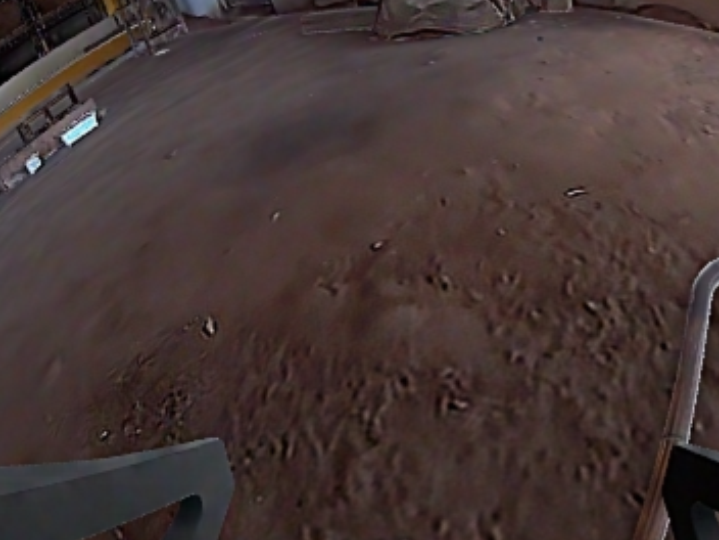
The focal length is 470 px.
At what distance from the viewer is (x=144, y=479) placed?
0.238 feet

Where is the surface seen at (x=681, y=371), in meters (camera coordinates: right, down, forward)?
(0.261, 0.087, 0.314)

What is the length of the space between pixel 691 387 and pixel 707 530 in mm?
311

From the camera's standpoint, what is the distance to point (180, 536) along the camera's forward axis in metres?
0.083

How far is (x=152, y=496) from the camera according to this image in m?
0.074

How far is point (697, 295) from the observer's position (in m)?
0.353

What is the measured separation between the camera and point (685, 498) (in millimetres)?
69

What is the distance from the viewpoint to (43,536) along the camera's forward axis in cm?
4.9

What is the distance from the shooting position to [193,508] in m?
0.089

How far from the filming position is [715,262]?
367mm

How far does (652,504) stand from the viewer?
252 millimetres

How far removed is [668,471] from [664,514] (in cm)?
25.1

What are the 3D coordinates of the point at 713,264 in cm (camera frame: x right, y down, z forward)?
(34.6, -0.4, 36.7)

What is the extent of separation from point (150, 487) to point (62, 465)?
17 mm

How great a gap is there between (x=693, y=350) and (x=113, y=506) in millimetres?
410

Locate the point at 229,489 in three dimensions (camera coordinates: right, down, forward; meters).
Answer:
(-0.033, 0.051, 0.101)

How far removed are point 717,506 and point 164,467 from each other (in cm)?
10.0
